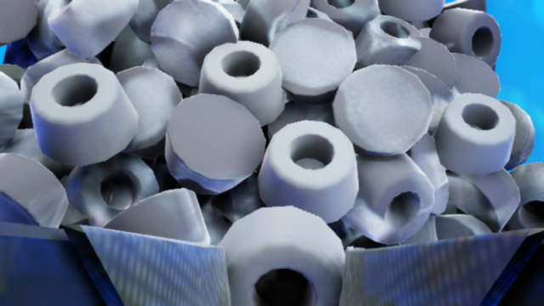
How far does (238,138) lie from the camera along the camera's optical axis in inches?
4.75

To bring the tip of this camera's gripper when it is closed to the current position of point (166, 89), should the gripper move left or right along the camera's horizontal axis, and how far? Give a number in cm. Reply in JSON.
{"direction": "left", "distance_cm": 2.7}

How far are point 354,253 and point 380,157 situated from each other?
0.194 feet

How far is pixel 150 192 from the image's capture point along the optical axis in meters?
0.129

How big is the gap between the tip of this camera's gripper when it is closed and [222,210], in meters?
0.046

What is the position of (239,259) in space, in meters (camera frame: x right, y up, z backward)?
(-0.005, -0.015, -0.078)

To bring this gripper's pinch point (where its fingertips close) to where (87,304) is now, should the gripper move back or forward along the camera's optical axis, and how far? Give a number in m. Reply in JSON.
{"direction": "back", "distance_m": 0.055}

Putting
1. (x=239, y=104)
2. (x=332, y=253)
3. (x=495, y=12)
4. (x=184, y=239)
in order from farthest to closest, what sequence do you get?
(x=495, y=12), (x=239, y=104), (x=184, y=239), (x=332, y=253)

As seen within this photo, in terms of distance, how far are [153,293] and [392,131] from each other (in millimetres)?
93

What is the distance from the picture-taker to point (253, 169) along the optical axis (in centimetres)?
11.8

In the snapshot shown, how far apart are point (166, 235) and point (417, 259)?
0.070 metres

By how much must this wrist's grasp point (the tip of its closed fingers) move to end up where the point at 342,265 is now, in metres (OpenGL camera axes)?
(0.009, 0.004, 0.000)

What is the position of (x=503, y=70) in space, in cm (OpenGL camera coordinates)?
(7.7, 2.7, -18.0)

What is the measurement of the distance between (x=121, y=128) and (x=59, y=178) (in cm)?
2.6

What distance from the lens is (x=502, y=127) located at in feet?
0.455

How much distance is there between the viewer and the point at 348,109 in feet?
0.410

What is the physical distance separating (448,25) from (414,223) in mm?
73

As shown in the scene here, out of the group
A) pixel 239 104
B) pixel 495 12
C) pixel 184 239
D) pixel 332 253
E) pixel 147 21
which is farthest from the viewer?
pixel 495 12

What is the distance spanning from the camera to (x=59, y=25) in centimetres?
13.1

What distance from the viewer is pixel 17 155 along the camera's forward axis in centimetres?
10.8

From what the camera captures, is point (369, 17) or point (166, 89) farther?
point (369, 17)

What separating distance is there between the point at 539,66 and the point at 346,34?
6.6cm

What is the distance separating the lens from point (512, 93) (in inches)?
6.92

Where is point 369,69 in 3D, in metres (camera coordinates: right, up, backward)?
(0.023, 0.020, -0.128)

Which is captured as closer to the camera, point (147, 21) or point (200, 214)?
point (200, 214)

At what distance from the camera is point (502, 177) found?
143 mm

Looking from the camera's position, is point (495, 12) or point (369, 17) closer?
point (369, 17)
